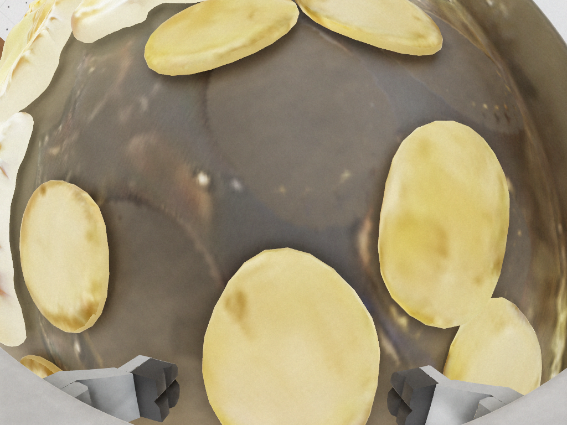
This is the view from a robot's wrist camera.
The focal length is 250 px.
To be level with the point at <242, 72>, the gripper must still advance 0.6 inches.
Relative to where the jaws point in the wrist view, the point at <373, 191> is 2.9 inches up.
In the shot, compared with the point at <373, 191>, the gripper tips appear lower.
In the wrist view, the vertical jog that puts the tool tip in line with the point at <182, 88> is 5.1 inches up.
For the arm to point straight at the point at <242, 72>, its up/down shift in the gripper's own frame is 5.3 inches up.
